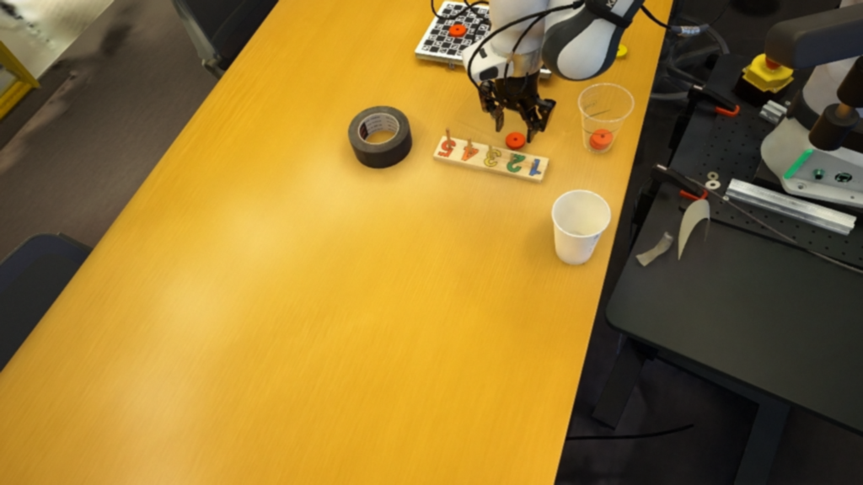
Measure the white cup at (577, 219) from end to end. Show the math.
Real size ≈ 12.0 cm
Endpoints: (557, 255), (593, 192)
Size in pixels = √((593 − 557)² + (255 − 192)²) = 73 px
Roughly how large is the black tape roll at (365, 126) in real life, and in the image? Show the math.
Real size ≈ 11.8 cm
Endpoints: (351, 146), (410, 127)
Size in pixels = √((410 − 351)² + (146 − 127)²) = 62 px
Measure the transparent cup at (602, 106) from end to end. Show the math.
Real size ≈ 11.4 cm
Endpoints: (583, 141), (616, 84)
Size in pixels = √((616 − 583)² + (141 − 84)²) = 66 px
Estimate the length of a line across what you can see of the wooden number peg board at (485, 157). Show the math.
Real size ≈ 21.4 cm
Endpoints: (439, 143), (544, 175)
Size in pixels = √((544 − 439)² + (175 − 143)²) = 110 px
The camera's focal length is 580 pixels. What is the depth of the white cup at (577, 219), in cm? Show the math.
Distance from the camera = focal length × real size / size in pixels = 580 × 12.0 / 73 = 95.3 cm
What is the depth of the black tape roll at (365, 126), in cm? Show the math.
Distance from the camera = focal length × real size / size in pixels = 580 × 11.8 / 62 = 110.4 cm
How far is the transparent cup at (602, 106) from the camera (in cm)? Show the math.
Distance from the camera = focal length × real size / size in pixels = 580 × 11.4 / 66 = 100.2 cm
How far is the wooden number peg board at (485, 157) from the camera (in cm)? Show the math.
Distance from the camera = focal length × real size / size in pixels = 580 × 21.4 / 110 = 112.8 cm
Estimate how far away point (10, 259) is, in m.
1.061
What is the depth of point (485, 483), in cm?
81.0
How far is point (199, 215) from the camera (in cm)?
111.5
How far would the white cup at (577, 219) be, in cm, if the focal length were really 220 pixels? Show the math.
Distance from the camera = focal length × real size / size in pixels = 220 × 12.0 / 73 = 36.2 cm
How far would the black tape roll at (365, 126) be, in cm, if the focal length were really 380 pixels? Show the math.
Distance from the camera = focal length × real size / size in pixels = 380 × 11.8 / 62 = 72.3 cm
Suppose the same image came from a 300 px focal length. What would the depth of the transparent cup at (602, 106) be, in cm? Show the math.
Distance from the camera = focal length × real size / size in pixels = 300 × 11.4 / 66 = 51.8 cm
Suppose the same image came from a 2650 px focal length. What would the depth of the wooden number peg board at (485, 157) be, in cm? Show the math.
Distance from the camera = focal length × real size / size in pixels = 2650 × 21.4 / 110 = 515.5 cm
